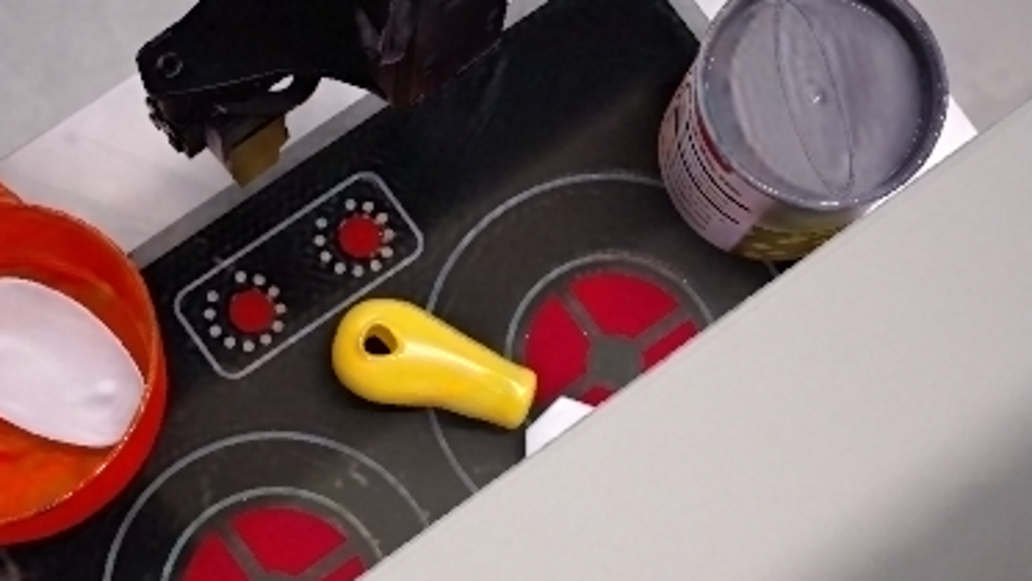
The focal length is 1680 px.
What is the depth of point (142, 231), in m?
0.47
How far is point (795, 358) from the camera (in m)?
0.18
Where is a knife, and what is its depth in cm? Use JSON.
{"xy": [413, 363], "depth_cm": 44.1}
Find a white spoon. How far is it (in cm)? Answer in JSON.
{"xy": [53, 374], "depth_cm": 44.0}
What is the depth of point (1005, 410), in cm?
17.9
